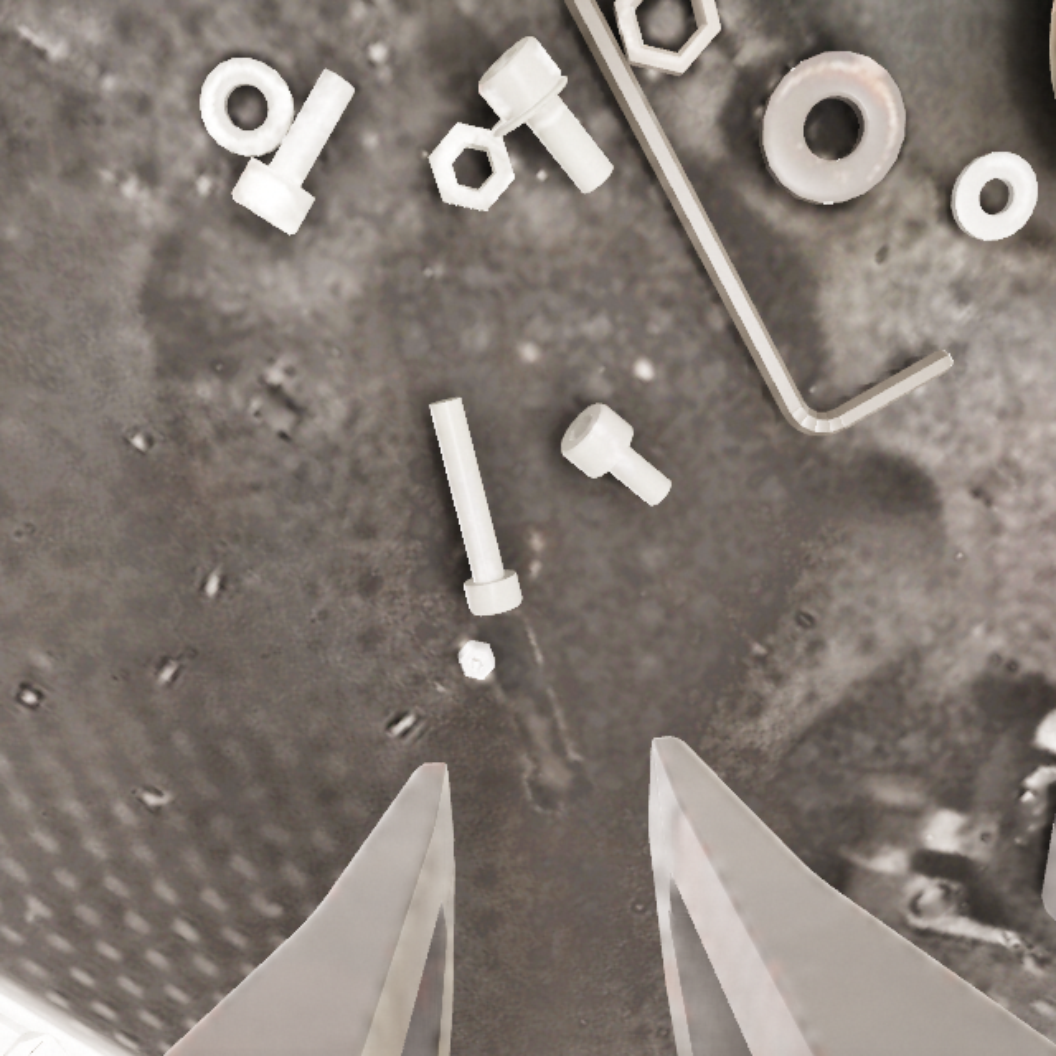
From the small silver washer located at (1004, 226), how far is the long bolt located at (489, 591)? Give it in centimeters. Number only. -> 9.0
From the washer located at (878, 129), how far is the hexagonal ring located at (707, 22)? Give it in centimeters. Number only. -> 2.8
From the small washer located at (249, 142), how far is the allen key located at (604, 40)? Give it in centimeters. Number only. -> 5.0
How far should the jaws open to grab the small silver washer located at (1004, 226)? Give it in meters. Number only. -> 0.012
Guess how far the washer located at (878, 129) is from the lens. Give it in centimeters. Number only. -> 13.9
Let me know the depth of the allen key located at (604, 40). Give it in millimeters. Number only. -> 135
